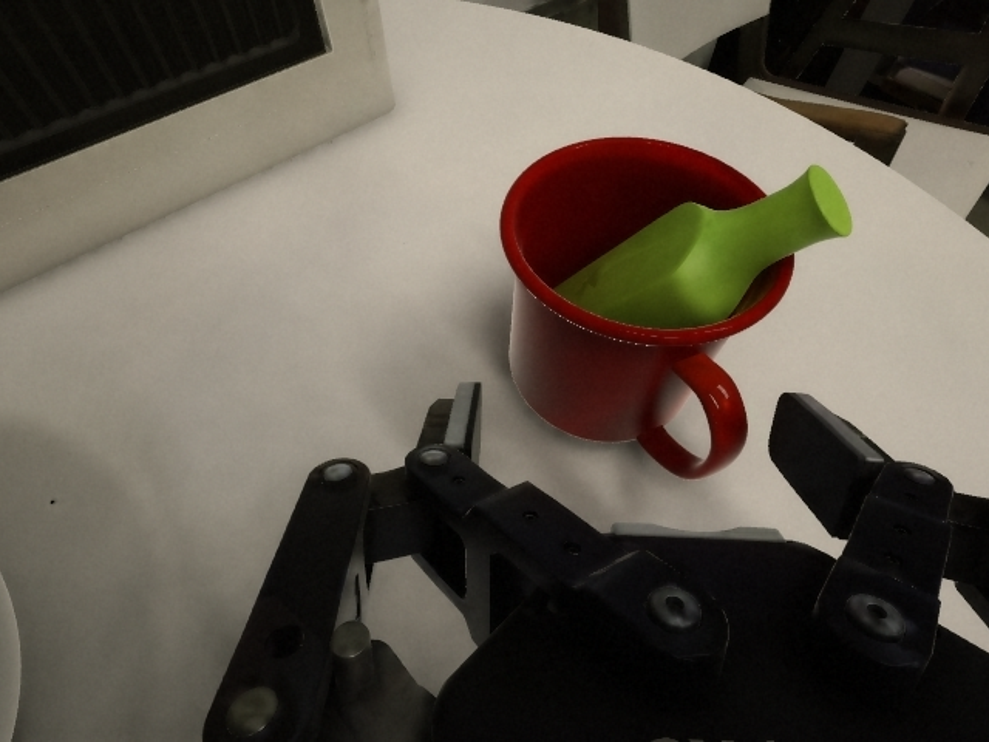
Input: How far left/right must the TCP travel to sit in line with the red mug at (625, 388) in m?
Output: 0.005 metres right.
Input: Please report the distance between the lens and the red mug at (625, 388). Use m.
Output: About 0.179 metres.
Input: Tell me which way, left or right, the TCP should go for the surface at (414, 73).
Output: Left.
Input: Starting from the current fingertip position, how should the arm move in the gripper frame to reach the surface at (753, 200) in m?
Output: 0.049 metres right; 0.056 metres up; 0.038 metres forward.
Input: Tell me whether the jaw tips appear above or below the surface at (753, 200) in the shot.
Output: Below.
